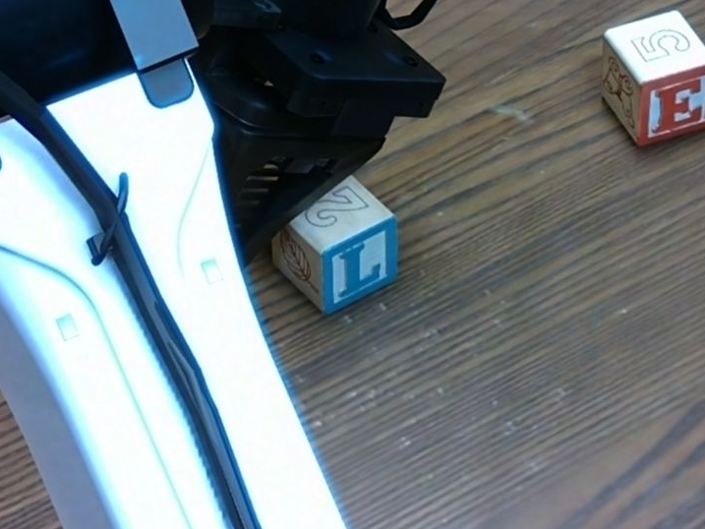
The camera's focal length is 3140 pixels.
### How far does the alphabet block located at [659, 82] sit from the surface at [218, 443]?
Roughly 18.0 inches in a straight line.

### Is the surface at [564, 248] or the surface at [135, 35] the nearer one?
The surface at [135, 35] is closest.

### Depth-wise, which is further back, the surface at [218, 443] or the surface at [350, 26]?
The surface at [350, 26] lies farther out.

